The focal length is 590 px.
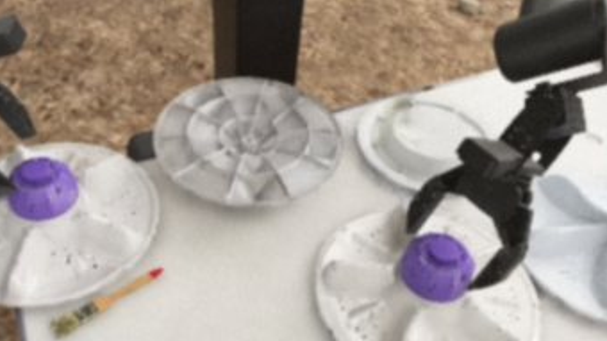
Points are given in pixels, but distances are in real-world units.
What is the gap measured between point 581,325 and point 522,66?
38.4 centimetres

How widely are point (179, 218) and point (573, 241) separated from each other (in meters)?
0.600

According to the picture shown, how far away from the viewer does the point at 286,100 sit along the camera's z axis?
1.080m

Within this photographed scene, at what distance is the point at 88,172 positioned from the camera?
0.884 meters

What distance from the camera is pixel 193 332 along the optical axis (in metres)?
0.768

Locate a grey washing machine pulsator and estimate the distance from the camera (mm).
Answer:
[240,141], 1015 mm

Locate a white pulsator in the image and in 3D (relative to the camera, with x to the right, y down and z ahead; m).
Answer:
(38, 243), at (-0.367, 0.103, 0.798)

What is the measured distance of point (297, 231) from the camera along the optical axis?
91.1cm

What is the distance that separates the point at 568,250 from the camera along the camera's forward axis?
0.909m

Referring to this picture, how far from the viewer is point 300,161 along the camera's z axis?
0.944m

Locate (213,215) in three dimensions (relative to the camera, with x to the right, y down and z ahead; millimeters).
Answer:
(-142, 72, 917)

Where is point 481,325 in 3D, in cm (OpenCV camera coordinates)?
(23.2, 20.6, 77.6)

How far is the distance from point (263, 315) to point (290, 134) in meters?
0.321

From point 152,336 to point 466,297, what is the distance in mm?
421

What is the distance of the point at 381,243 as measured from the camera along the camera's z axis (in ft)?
2.903

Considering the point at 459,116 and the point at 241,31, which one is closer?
the point at 459,116

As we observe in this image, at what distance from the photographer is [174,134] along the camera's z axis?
0.961 m

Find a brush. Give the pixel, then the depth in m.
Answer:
(83,313), 0.762 m
